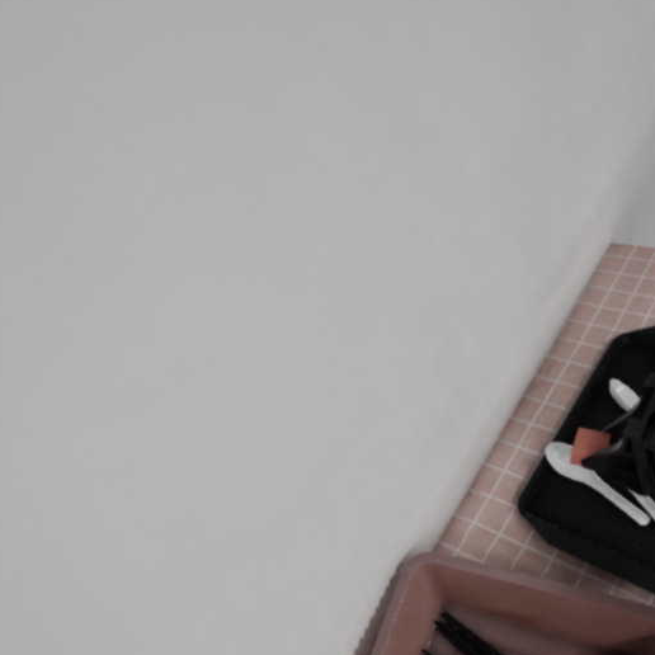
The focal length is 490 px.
- the white spoon seen at [560, 463] depth estimate: 624 mm
- deeper object, the spot at pixel [441, 580] vs the spot at pixel [350, 513]: the spot at pixel [441, 580]
- the spot at pixel [606, 144] camera distance: 795 mm
